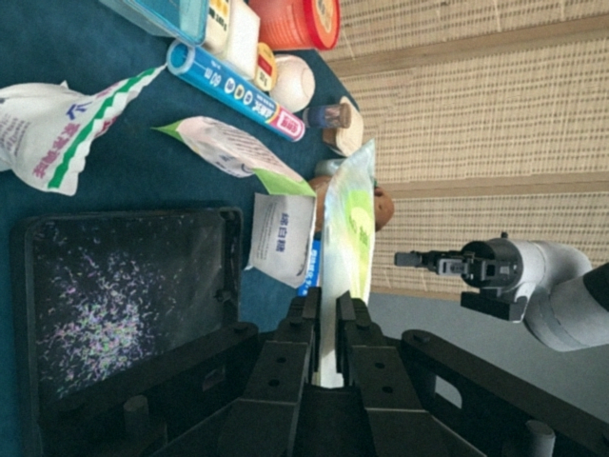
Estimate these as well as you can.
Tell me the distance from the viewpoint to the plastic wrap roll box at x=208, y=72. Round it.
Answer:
40 cm, roughly.
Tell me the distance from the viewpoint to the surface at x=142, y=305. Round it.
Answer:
39 cm, roughly.
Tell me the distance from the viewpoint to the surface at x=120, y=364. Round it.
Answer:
37 cm, roughly.
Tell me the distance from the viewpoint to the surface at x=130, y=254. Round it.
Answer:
37 cm, roughly.
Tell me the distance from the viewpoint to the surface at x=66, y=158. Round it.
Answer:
18 cm, roughly.
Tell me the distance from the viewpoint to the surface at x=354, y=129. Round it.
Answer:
85 cm, roughly.
